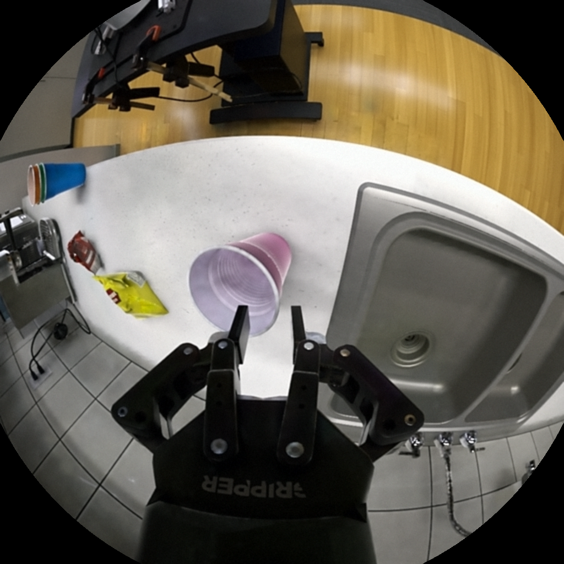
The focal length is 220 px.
Fingertips to the yellow snack bag @ (143, 305), what's the distance?
Something like 35.1 cm.
Fingertips to point (504, 204), what's the distance?
Something like 32.1 cm.
Fingertips to point (294, 271), what's the distance?
Something like 14.3 cm.
Fingertips to the purple plastic cup @ (259, 263), what's the distance?
Something like 4.0 cm.
Fingertips to point (296, 282), what's the distance?
Something like 14.7 cm.
